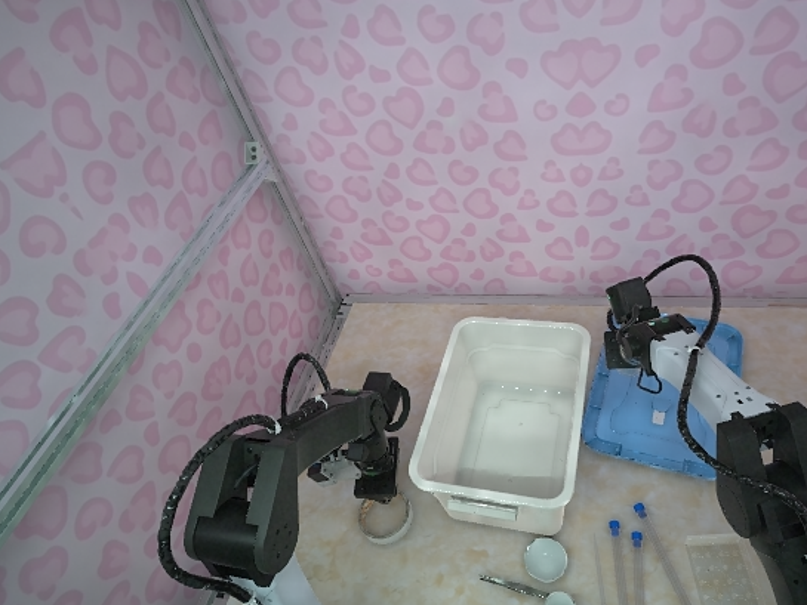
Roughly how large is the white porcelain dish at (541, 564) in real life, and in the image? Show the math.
Real size ~ 6.5 cm
Opposite edges: (530, 575), (560, 544)
Apparent size = sqrt((560 - 530)**2 + (575 - 544)**2) = 43 px
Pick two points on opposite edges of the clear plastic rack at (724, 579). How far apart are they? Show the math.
Real size ~ 8.1 cm
Opposite edges: (699, 596), (758, 580)
Apparent size = sqrt((758 - 699)**2 + (596 - 580)**2) = 61 px
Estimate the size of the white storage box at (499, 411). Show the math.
Real size ~ 33.8 cm
Opposite edges: (485, 523), (512, 318)
Apparent size = sqrt((512 - 485)**2 + (523 - 318)**2) = 207 px
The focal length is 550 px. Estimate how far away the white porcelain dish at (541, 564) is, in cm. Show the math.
Depth = focal length * real size / apparent size = 550 * 6.5 / 43 = 83.1 cm
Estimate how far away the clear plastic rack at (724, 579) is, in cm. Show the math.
Depth = focal length * real size / apparent size = 550 * 8.1 / 61 = 73.0 cm
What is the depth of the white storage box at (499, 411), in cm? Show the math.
Depth = focal length * real size / apparent size = 550 * 33.8 / 207 = 89.8 cm
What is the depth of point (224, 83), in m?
0.97
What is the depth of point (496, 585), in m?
0.84
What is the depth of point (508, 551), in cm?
87.2
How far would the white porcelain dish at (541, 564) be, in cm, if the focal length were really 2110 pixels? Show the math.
Depth = focal length * real size / apparent size = 2110 * 6.5 / 43 = 319.0 cm
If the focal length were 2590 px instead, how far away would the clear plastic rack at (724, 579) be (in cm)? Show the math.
Depth = focal length * real size / apparent size = 2590 * 8.1 / 61 = 343.9 cm
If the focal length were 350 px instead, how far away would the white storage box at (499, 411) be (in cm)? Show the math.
Depth = focal length * real size / apparent size = 350 * 33.8 / 207 = 57.1 cm
